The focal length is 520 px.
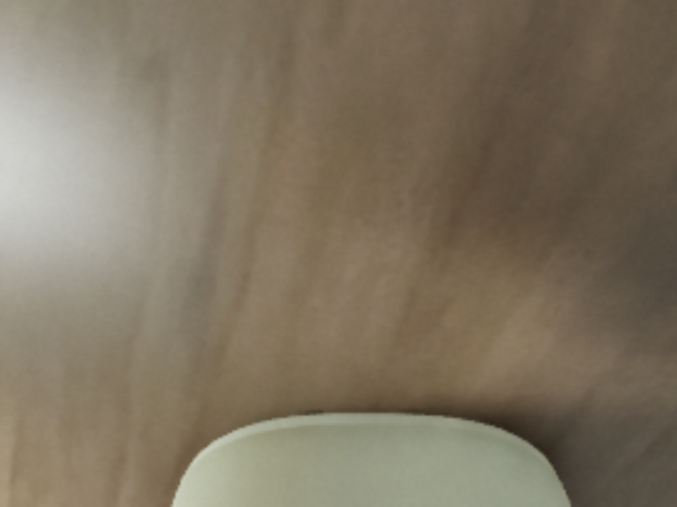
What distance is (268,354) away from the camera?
148mm

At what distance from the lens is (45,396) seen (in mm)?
158

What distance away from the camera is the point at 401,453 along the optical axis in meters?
0.135

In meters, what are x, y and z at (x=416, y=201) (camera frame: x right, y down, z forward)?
(0.020, -0.010, 0.130)

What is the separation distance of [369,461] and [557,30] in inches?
4.33

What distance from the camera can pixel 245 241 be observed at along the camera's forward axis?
0.450ft

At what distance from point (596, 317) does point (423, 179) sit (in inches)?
2.44

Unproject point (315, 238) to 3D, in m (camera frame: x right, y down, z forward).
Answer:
(-0.005, -0.001, 0.136)

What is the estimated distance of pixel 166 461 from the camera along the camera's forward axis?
0.165 m

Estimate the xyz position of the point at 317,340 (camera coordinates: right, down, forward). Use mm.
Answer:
(-5, 27, 146)

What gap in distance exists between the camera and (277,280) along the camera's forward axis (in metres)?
0.140

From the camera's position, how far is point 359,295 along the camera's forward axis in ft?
0.459

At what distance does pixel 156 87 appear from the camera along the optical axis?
12.6 cm

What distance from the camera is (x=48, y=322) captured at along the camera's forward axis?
0.149m
